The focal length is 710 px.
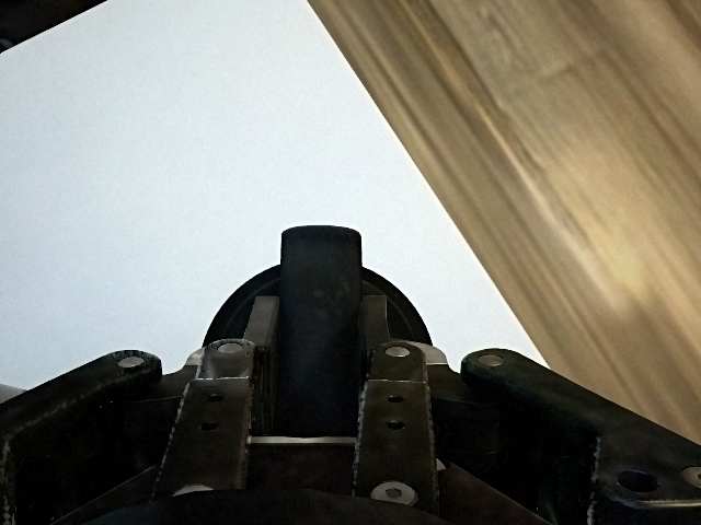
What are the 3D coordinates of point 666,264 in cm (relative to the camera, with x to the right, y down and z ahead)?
(50.8, 0.3, 115.0)

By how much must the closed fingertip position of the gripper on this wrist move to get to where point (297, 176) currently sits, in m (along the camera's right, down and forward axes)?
(-0.025, -0.072, 0.243)

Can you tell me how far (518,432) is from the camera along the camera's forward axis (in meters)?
0.147

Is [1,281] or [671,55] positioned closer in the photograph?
[1,281]

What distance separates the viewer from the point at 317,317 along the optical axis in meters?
0.183

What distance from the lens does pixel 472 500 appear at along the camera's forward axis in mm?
102

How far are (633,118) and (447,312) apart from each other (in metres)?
0.962

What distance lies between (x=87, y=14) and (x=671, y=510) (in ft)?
1.582

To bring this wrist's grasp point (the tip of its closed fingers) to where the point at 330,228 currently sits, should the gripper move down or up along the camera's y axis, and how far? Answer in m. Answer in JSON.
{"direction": "up", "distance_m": 0.029}

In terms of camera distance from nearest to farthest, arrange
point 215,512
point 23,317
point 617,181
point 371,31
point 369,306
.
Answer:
point 215,512
point 369,306
point 23,317
point 617,181
point 371,31

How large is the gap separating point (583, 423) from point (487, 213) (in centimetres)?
108.9

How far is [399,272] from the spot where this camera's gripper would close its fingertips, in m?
0.227

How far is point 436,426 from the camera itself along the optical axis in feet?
0.488

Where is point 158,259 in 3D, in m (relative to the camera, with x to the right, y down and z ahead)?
(-0.114, -0.002, 0.426)

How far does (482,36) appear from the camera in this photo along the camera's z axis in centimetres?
128.3

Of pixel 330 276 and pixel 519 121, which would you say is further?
pixel 519 121

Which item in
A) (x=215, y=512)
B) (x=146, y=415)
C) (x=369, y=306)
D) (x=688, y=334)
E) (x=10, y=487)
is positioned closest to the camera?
(x=215, y=512)

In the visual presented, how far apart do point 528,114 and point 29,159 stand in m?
0.957

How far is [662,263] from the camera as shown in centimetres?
115.1

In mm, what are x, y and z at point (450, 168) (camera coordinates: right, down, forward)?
(170, -159, 1211)

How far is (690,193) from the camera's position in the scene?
1.184m

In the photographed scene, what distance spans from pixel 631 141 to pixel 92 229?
1022 mm

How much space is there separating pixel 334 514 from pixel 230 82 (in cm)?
43.0

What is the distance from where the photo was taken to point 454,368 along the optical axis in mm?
401

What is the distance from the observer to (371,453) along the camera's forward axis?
10.2 cm

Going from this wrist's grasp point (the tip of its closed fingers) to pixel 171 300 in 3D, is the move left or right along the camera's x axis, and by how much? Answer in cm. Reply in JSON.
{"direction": "left", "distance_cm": 9.7}

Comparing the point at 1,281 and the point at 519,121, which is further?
the point at 519,121
